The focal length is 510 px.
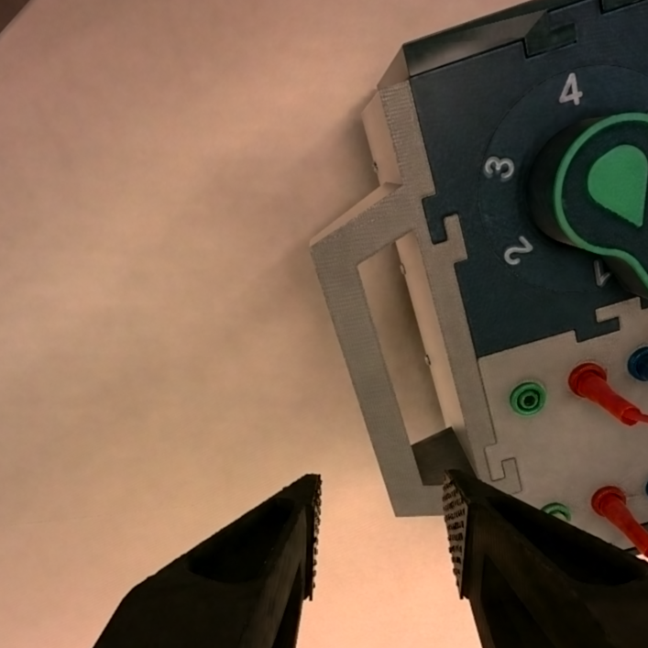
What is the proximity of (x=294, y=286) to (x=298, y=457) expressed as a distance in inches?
3.97

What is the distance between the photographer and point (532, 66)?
0.16 m

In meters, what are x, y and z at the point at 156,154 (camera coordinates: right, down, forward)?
(-0.080, -0.081, 0.244)

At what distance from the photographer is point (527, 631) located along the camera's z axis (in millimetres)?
100

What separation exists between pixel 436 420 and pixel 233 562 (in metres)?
0.21

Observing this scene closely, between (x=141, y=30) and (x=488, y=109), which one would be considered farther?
(x=141, y=30)

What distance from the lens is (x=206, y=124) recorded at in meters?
0.24

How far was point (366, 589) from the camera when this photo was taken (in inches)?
12.67

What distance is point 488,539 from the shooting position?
0.10 metres

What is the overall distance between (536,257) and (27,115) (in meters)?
0.23

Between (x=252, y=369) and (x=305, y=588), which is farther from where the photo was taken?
(x=252, y=369)

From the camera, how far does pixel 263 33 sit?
0.23 metres

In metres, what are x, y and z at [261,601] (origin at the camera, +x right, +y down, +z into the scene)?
(-0.009, 0.039, 0.072)

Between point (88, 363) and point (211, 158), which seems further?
point (88, 363)

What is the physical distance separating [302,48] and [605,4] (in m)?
0.13

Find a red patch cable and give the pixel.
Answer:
[629, 412]

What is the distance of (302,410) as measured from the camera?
285mm

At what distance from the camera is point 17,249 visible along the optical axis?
25.7cm
